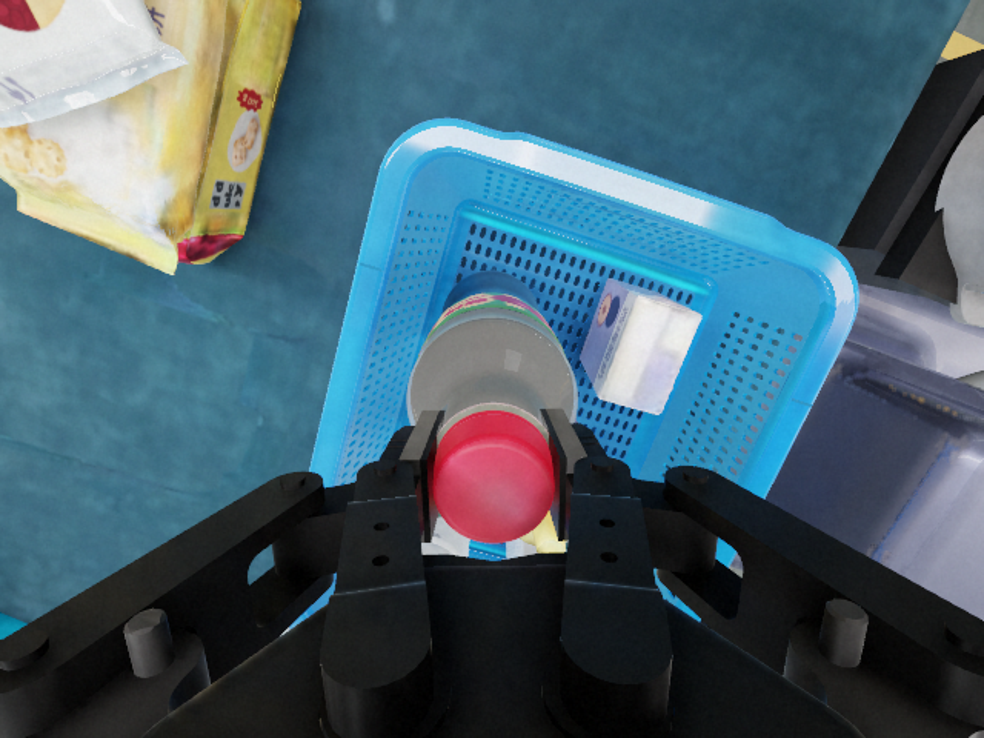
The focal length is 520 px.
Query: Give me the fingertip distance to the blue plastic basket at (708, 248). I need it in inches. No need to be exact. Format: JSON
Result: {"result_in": 9}
